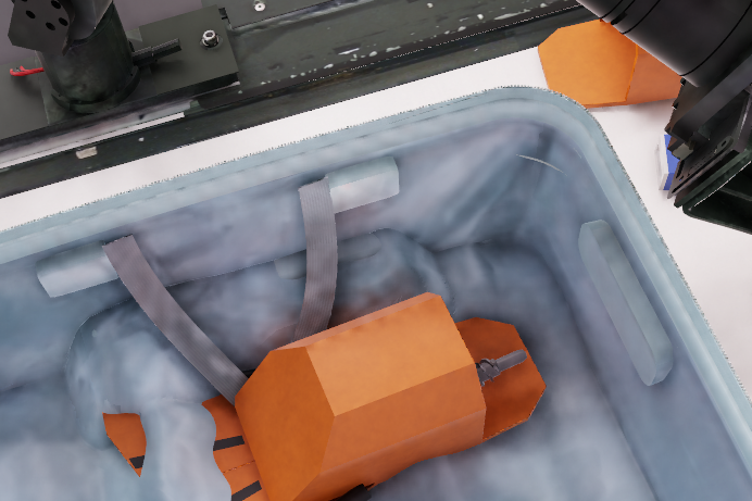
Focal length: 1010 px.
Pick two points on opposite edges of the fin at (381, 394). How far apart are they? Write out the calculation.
Physical size ≈ 18.9 cm
Endpoints: (228, 483), (506, 323)
Size in pixels = sqrt((506 - 228)^2 + (483 - 323)^2) = 321 px
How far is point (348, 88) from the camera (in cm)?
72.4
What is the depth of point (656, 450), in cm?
55.3
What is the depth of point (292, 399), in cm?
54.4
